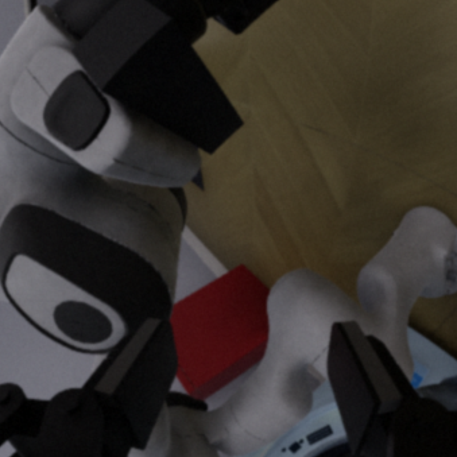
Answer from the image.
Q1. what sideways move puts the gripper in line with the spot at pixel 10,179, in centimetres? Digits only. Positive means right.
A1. -11.3

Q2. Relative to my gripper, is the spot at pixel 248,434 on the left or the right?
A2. left

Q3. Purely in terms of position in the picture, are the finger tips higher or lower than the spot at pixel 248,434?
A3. higher

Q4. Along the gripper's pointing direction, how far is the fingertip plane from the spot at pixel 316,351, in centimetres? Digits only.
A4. 21.4

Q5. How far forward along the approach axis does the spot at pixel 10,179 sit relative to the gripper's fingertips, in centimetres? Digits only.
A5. 1.8

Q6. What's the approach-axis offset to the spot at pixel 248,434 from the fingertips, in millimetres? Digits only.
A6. 186

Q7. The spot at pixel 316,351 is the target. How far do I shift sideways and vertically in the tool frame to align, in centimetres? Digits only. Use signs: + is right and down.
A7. [+7.2, +16.6]

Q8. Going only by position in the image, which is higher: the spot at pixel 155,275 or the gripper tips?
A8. the spot at pixel 155,275

